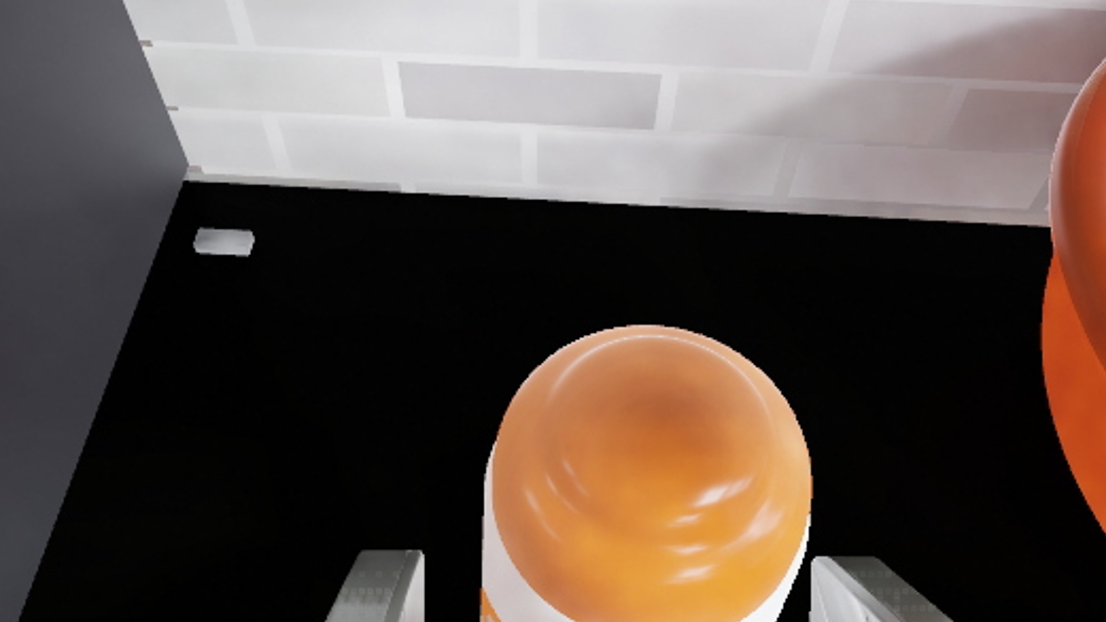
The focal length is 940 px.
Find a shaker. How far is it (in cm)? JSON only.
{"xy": [695, 521], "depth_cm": 7.4}
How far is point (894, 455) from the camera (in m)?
0.14
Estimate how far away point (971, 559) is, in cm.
13.3
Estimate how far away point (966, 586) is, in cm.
13.1
